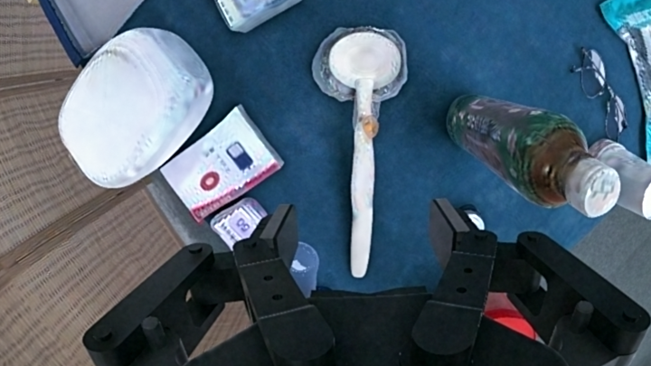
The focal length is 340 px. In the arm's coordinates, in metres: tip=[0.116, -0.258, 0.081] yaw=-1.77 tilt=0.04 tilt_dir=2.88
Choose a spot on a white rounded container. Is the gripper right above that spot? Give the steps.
White rounded container: pixel (151, 97)
Going straight down, the gripper lands at: (358, 137)
Offset right in the picture: about -0.164 m
Offset up in the picture: about 0.057 m
Picture right, in the arm's axes = (cos(yaw), sin(yaw)) = (cos(-1.77), sin(-1.77)) = (-0.198, -0.980)
Picture up, in the arm's axes = (-sin(yaw), cos(yaw)) = (0.980, -0.198)
Move = offset right * picture right + offset up * picture up = -0.164 * (-0.198, -0.980) + 0.057 * (0.980, -0.198) = (0.088, 0.149) m
Goal = tip + move = (0.116, -0.258) + (0.088, 0.149) = (0.204, -0.109) m
Length of the move = sqrt(0.088^2 + 0.149^2) = 0.173 m
Lined up (within 0.02 m)? 0.173 >= 0.02, so no
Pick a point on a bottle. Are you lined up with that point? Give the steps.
Bottle: pixel (542, 159)
Going straight down, the gripper lands at: (358, 137)
Offset right in the picture: about 0.106 m
Offset up in the picture: about 0.016 m (measured parallel to the ground, though from here the point appears below the landing spot)
Picture right, in the arm's axes = (cos(yaw), sin(yaw)) = (cos(-1.77), sin(-1.77)) = (-0.198, -0.980)
Picture up, in the arm's axes = (-sin(yaw), cos(yaw)) = (0.980, -0.198)
Move = offset right * picture right + offset up * picture up = 0.106 * (-0.198, -0.980) + 0.016 * (0.980, -0.198) = (-0.005, -0.107) m
Goal = tip + move = (0.116, -0.258) + (-0.005, -0.107) = (0.111, -0.365) m
Length of the move = sqrt((-0.005)^2 + (-0.107)^2) = 0.107 m
Lined up (within 0.02 m)? 0.107 >= 0.02, so no
